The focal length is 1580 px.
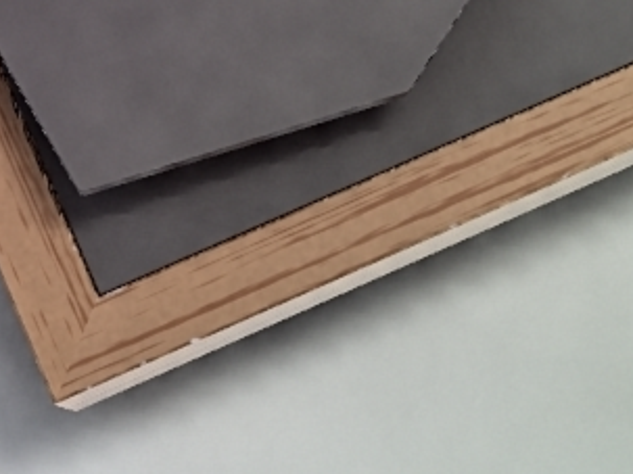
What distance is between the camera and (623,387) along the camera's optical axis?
205mm

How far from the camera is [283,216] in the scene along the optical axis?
0.608ft

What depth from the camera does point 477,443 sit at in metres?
0.204

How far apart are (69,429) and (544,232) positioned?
67mm

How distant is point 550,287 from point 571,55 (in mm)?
34

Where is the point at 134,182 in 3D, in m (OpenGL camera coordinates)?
(-0.021, 0.006, -0.184)

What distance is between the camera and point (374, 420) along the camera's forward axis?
204 millimetres

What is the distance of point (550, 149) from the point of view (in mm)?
185

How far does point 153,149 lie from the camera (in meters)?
0.176

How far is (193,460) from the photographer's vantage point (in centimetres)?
20.3

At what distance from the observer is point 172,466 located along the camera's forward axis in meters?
0.203

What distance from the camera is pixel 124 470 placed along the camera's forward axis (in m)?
0.202

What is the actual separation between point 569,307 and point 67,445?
0.220 ft

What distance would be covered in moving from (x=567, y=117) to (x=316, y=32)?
0.103 ft

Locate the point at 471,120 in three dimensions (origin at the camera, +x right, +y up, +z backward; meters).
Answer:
(0.018, 0.014, -0.186)

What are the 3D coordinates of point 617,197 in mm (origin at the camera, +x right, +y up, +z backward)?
(40, 5, -209)
